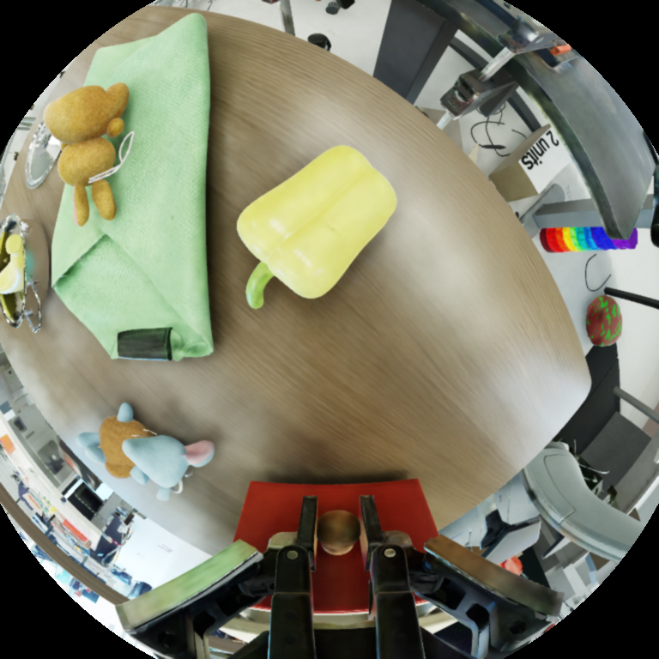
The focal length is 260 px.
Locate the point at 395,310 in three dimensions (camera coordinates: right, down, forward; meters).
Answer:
(0.033, -0.010, 0.128)

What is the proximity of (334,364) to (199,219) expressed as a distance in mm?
101

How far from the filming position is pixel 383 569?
0.060 meters

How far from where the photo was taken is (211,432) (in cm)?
15.0

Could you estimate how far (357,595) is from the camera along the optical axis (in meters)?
0.073

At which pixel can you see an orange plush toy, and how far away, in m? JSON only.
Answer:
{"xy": [101, 161], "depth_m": 0.075}

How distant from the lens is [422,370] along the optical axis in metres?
0.137

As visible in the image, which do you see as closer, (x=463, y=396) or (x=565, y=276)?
(x=463, y=396)

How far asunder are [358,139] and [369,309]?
0.089m

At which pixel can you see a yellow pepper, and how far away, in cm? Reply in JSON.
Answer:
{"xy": [299, 214], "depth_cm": 7.6}

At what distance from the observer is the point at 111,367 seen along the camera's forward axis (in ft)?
0.456

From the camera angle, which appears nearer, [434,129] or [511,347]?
[434,129]

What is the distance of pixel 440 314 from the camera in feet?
0.420

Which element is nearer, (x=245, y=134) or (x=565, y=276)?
(x=245, y=134)

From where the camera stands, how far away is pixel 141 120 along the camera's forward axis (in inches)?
3.15

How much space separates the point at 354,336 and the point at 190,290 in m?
0.086

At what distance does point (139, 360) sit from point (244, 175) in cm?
13.2

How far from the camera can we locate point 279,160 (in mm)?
107

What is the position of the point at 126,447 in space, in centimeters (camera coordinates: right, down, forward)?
(-12.0, 7.0, 10.7)
